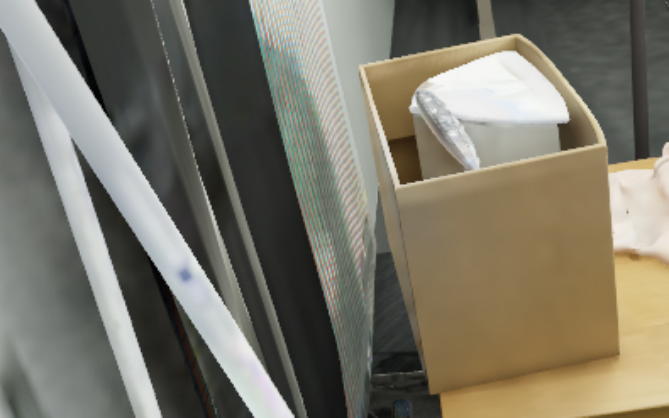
Prompt: Is the cardboard box seen at column 529, row 307 farther from the camera than the spot at column 297, row 71, or is it the other way around?
Response: The spot at column 297, row 71

Prompt: Estimate the true distance between the spot at column 144, row 273 and the cardboard box seen at column 529, row 307.
Response: About 1.6 feet

Prompt: What is the distance between the camera and the spot at column 261, row 173?
Response: About 4.1 feet

